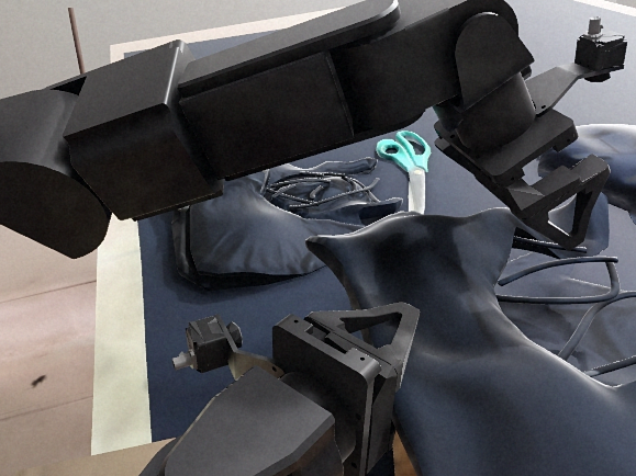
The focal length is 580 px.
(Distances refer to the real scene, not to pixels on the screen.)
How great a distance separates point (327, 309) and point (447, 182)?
0.937 ft

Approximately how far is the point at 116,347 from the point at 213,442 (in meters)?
0.315

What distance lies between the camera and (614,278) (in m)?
0.464

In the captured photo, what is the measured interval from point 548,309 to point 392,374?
272 millimetres

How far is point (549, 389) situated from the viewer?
329 millimetres

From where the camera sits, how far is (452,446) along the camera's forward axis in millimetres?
310

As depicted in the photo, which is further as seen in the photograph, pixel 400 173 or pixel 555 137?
pixel 400 173

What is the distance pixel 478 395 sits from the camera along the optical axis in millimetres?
326

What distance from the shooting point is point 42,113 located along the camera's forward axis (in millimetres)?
409

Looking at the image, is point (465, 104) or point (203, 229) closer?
point (465, 104)

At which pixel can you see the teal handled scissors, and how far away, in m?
(403,154), 0.820 m

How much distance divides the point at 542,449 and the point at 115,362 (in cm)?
37.9

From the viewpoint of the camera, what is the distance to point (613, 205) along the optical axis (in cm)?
67.7

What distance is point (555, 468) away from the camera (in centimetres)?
30.2

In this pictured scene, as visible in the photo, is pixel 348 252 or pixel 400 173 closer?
pixel 348 252

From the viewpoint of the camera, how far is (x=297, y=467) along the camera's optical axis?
267mm

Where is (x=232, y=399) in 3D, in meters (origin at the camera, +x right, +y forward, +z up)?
(-0.043, 0.290, -0.081)

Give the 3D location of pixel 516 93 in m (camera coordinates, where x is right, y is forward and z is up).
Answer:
(0.136, 0.393, 0.099)
